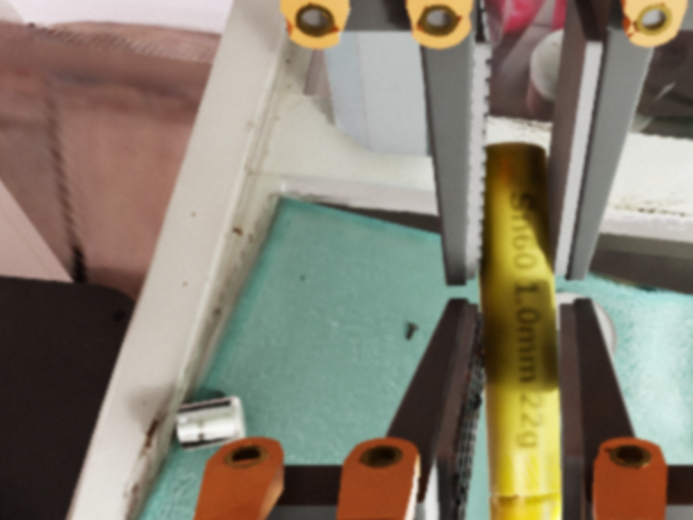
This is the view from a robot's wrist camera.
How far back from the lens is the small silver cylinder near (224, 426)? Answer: Roughly 13.1 in
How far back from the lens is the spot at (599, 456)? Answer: Roughly 4.9 in
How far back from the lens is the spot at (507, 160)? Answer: Roughly 7.9 in
